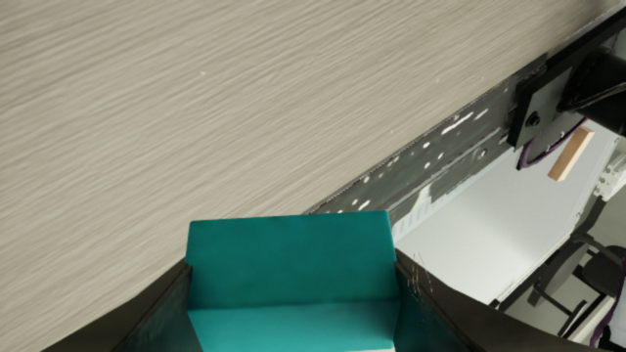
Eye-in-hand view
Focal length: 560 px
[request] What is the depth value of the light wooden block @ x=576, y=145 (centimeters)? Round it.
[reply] 69 centimeters
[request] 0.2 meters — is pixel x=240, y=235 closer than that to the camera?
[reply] Yes
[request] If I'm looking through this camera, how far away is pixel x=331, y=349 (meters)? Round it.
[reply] 0.14 meters
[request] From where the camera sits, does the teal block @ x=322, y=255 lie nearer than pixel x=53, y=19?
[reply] Yes
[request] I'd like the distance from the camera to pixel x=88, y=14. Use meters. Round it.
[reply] 0.20 meters
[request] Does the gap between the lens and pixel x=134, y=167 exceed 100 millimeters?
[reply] Yes
